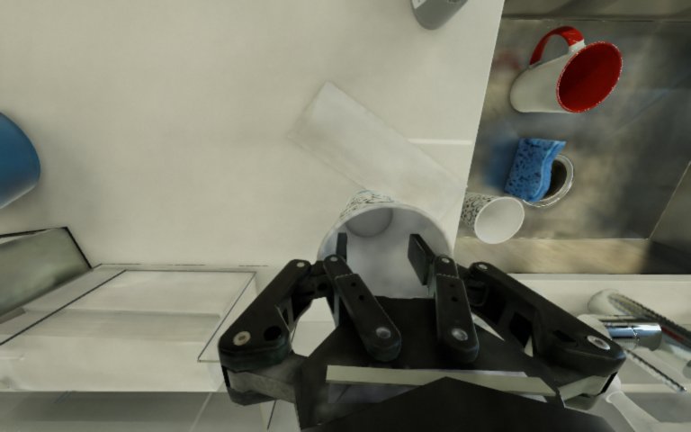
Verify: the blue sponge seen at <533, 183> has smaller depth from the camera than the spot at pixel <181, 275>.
no
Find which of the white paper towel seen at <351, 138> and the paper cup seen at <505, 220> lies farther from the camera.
the paper cup
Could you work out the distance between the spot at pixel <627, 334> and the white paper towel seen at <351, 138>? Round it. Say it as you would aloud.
forty-five centimetres
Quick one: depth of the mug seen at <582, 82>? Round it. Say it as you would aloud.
thirty-five centimetres
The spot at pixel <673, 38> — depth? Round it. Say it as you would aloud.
thirty-eight centimetres
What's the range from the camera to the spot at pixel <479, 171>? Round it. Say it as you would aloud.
forty-six centimetres
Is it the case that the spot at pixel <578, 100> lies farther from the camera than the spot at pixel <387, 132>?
yes
